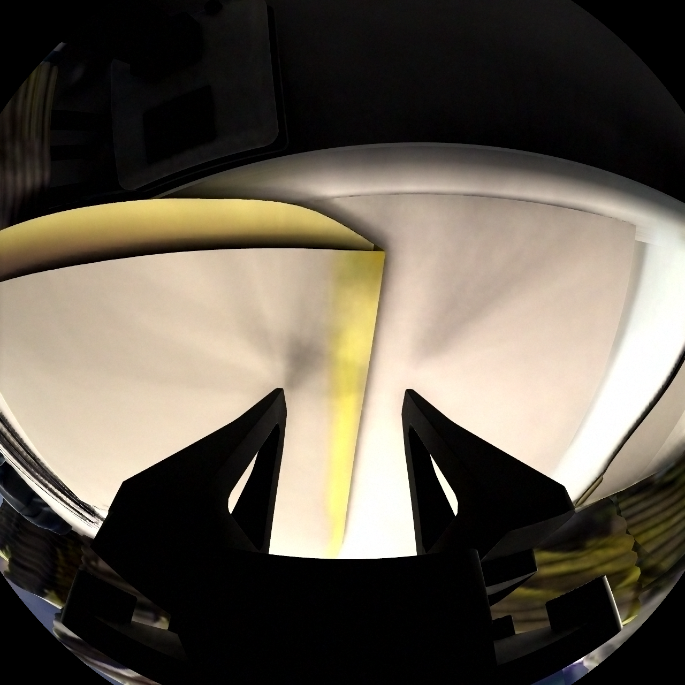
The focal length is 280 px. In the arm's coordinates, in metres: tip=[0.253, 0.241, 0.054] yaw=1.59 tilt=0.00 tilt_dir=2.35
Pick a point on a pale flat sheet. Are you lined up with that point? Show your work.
Pale flat sheet: at (636, 452)
Where the gripper would land: (344, 389)
Gap right in the image ≈ 0.324 m
Gap up in the image ≈ -0.115 m
Image right, in the arm's axes = (cos(yaw), sin(yaw)) = (cos(1.59), sin(1.59)) = (-0.019, 1.000)
Image up, in the arm's axes = (-sin(yaw), cos(yaw)) = (-1.000, -0.019)
Move = gap right * image right + gap up * image up = 0.324 * (-0.019, 1.000) + (-0.115) * (-1.000, -0.019) = (0.109, 0.326) m
Target = tip + move = (0.253, 0.241) + (0.109, 0.326) = (0.362, 0.567) m
Length of the move = sqrt(0.109^2 + 0.326^2) = 0.344 m
Lined up (within 0.02 m)? 0.344 >= 0.02, so no
